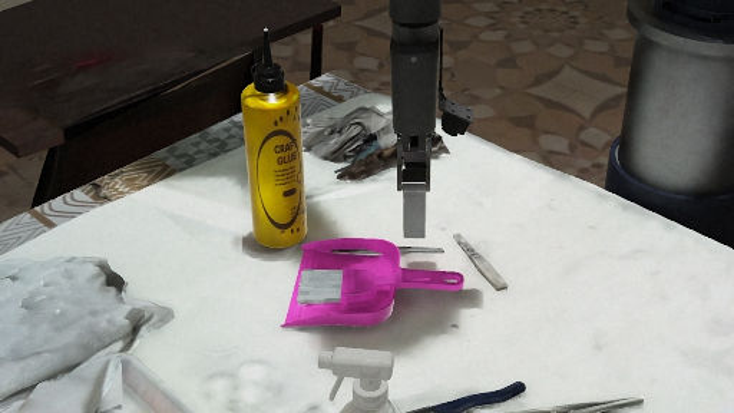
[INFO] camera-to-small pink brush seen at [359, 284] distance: 104.4 cm
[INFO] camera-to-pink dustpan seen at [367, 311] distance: 103.0 cm
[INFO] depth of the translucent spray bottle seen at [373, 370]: 73.8 cm
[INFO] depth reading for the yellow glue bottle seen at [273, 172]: 106.6 cm
